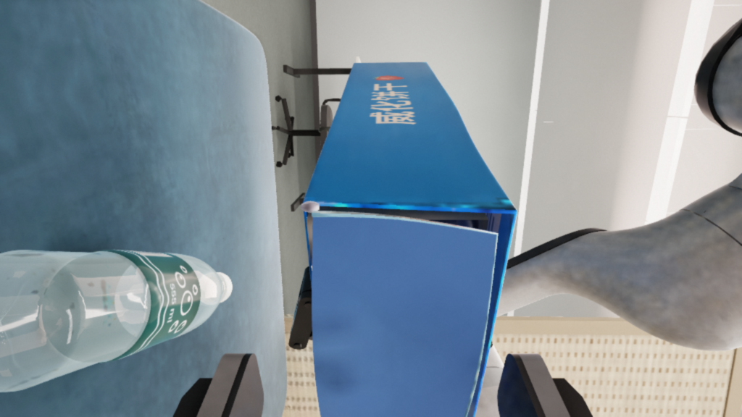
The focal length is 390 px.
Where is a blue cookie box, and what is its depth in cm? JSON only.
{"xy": [407, 148], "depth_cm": 12.1}
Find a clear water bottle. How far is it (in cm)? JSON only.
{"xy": [131, 308], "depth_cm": 20.7}
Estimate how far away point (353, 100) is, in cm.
17.7
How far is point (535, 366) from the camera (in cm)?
9.0
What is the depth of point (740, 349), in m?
0.814
